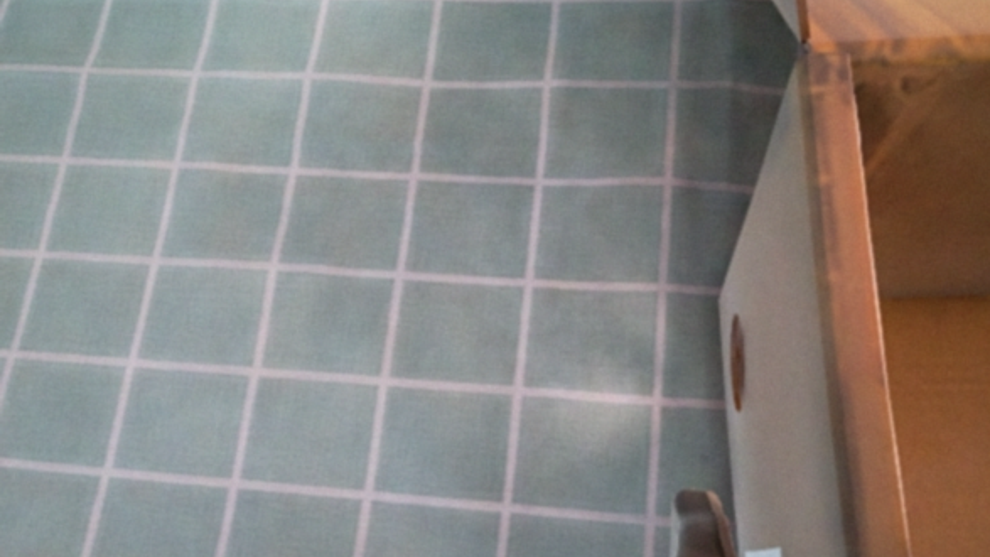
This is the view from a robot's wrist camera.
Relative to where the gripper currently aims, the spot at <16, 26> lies twenty-eight centimetres to the left and ten centimetres up.
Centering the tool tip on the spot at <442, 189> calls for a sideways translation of nine centimetres to the left.
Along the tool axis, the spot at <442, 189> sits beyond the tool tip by seventeen centimetres.
